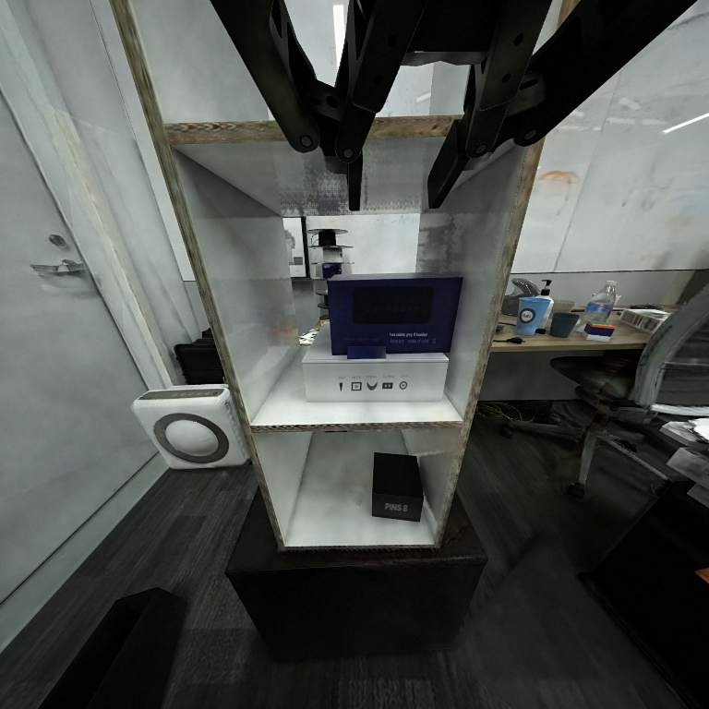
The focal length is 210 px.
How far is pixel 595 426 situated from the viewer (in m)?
1.029

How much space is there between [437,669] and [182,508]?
108.1 cm

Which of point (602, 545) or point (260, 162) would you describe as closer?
point (260, 162)

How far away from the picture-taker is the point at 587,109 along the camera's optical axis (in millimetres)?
947

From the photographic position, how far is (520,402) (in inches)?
62.29

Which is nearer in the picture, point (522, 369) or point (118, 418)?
point (118, 418)

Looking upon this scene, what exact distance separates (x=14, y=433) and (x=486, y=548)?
1714 millimetres

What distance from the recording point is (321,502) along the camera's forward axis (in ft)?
1.561

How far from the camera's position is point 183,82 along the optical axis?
183 mm

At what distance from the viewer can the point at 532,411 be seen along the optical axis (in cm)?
144.7

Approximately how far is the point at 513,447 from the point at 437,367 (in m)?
1.324

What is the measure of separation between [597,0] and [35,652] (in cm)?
148.5

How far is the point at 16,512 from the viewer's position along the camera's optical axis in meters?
0.714

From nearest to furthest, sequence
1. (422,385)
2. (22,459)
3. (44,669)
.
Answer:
(422,385), (44,669), (22,459)

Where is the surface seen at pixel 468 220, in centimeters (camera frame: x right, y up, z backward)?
(13.9, 16.4, -25.7)

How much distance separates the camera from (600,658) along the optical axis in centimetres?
57.3

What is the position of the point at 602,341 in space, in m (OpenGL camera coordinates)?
(0.881, 0.048, -0.749)

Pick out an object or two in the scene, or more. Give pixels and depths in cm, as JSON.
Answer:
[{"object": "dark blue box", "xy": [390, 323], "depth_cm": 29.5}, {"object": "white box", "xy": [326, 375], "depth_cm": 30.6}, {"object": "chair", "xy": [675, 366], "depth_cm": 66.6}]
